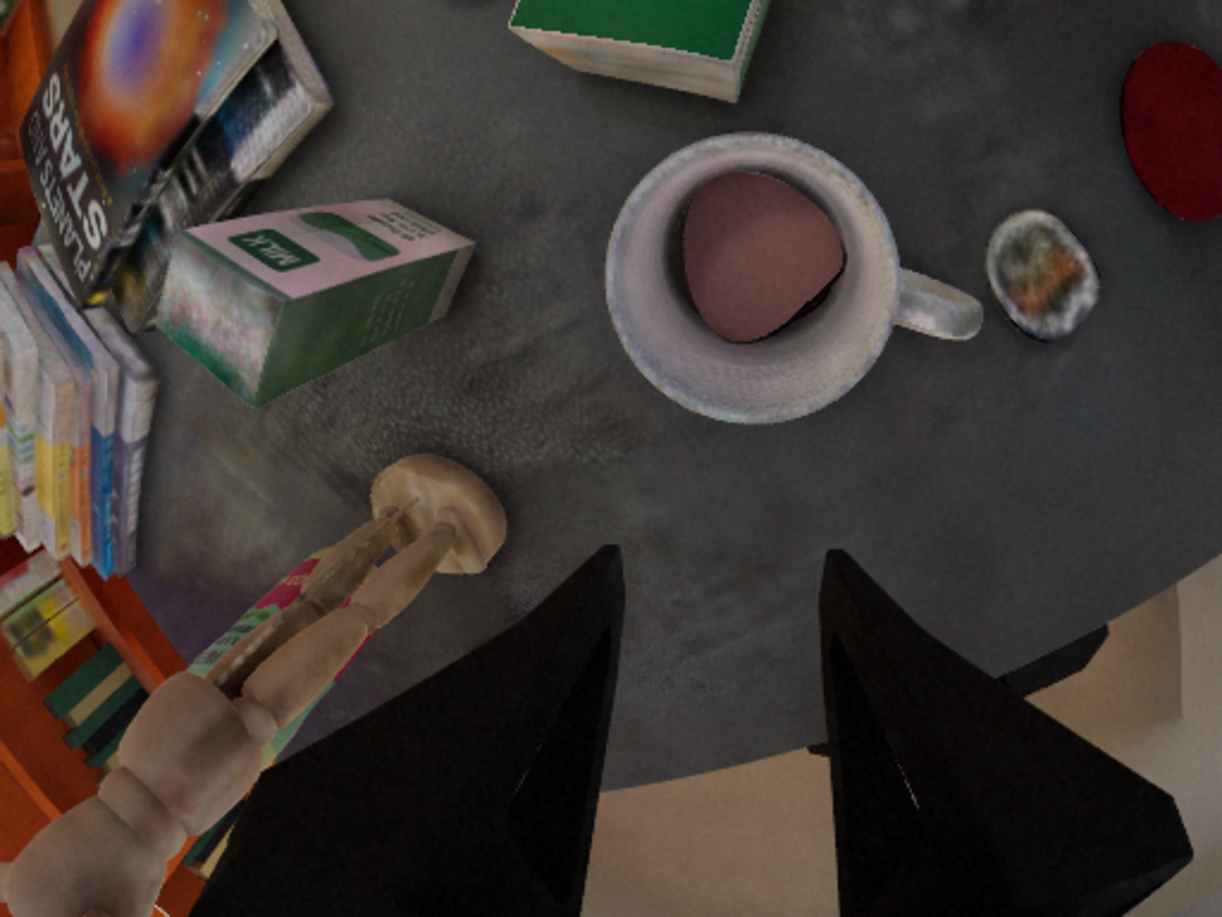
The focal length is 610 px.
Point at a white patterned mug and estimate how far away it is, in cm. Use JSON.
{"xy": [869, 314], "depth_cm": 16.6}
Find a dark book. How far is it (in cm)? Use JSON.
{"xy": [134, 29], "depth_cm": 18.3}
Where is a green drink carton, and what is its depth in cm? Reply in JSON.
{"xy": [361, 280], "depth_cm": 16.9}
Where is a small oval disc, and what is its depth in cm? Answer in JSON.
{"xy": [1060, 278], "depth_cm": 22.4}
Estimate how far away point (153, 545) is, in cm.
36.4
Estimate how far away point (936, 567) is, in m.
0.276
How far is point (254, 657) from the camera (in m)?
0.161
